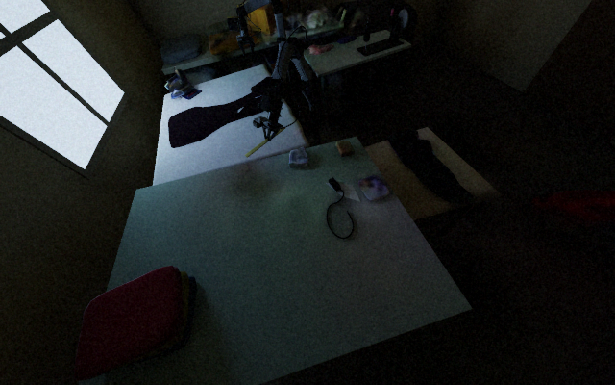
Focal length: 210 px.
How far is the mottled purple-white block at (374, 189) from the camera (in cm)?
100.2
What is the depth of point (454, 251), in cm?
154.2
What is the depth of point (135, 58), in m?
1.975
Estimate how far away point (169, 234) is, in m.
0.935
